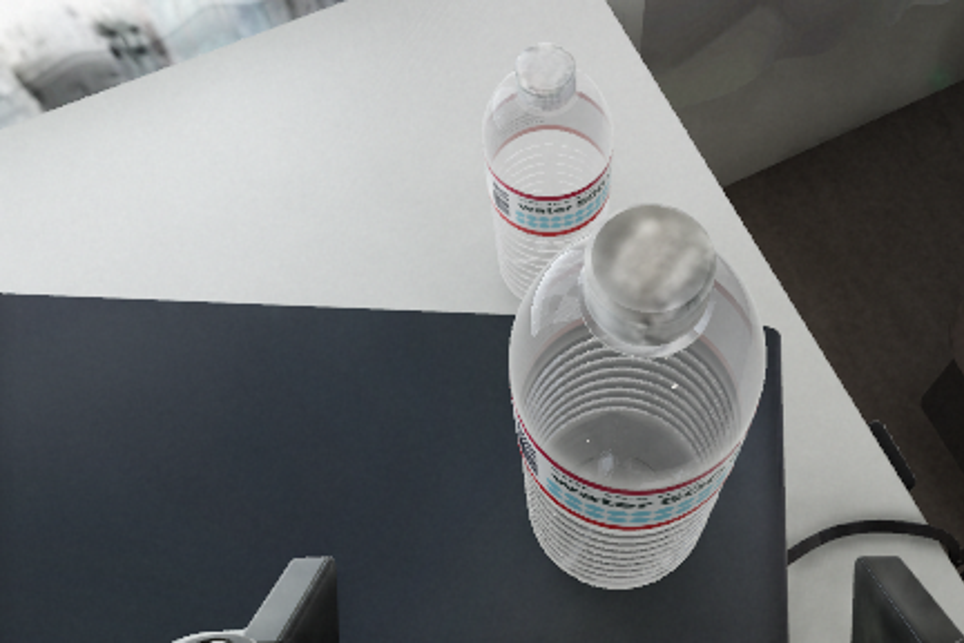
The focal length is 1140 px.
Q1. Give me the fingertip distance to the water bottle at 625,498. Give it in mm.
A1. 78

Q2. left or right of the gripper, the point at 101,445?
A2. left

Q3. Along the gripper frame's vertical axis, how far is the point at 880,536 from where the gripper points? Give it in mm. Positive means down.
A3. 131

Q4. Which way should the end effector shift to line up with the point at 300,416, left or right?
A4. left

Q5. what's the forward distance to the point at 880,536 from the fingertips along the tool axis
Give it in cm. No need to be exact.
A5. 40

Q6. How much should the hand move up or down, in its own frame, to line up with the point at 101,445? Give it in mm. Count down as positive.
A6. 32

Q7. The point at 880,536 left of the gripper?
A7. no

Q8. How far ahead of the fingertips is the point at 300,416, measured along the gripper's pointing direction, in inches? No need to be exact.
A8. 9

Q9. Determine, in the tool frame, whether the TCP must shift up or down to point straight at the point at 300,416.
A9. down

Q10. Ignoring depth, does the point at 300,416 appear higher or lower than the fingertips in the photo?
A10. higher

